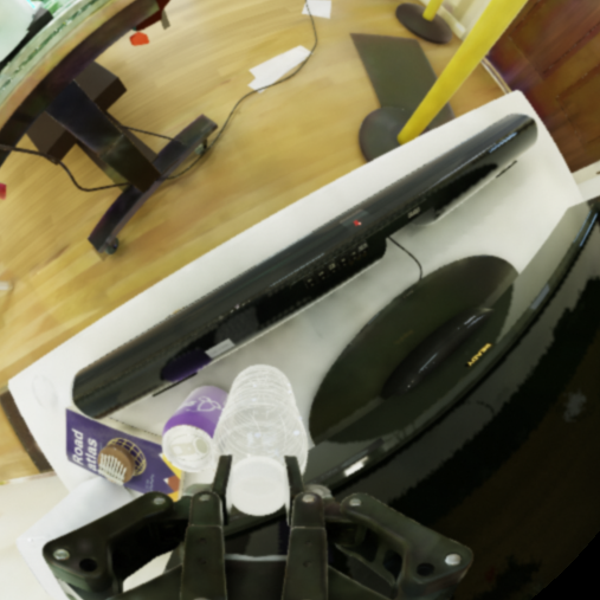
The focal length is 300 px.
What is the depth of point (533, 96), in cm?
93.3
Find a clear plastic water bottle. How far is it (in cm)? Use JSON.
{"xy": [262, 401], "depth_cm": 18.1}
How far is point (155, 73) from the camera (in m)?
1.138
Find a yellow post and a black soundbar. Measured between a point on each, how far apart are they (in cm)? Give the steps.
Yellow post: at (381, 126), depth ≈ 103.5 cm
Black soundbar: at (482, 155), depth ≈ 30.2 cm
Difference across the image ≈ 44.3 cm
Depth difference = 103.5 - 30.2 = 73.3 cm
Total distance = √(difference across the image² + depth difference²) = √(44.3² + 73.3²) = 85.6 cm
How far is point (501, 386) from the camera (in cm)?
19.5
